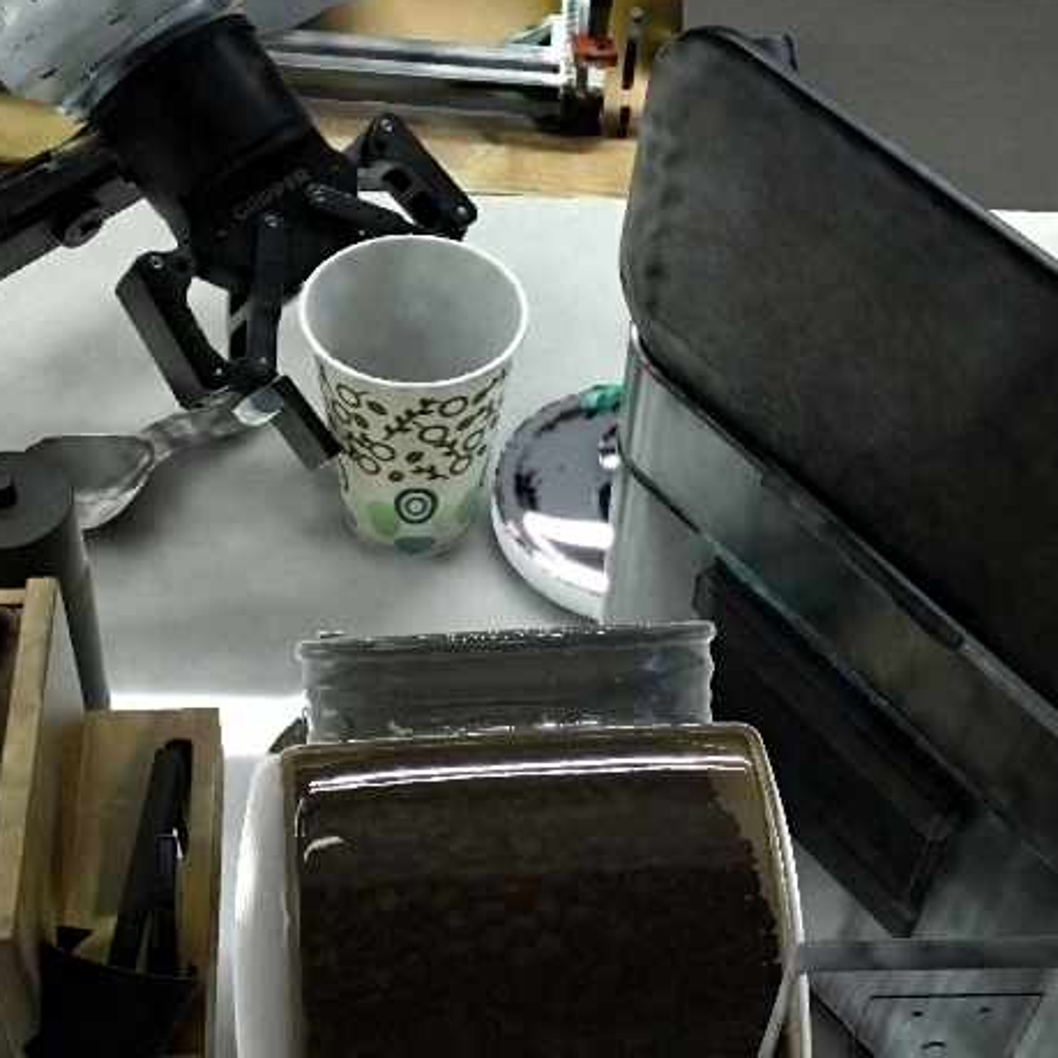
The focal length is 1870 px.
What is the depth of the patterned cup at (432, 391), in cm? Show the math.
Real size ≈ 12.8 cm
Edges: (393, 235), (468, 532)
Apparent size = sqrt((468 - 393)^2 + (532 - 235)^2) = 306 px
Depth = focal length * real size / apparent size = 1870 * 12.8 / 306 = 78.2 cm
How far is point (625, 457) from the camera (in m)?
0.604
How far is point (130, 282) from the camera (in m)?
0.712
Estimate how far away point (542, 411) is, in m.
0.827
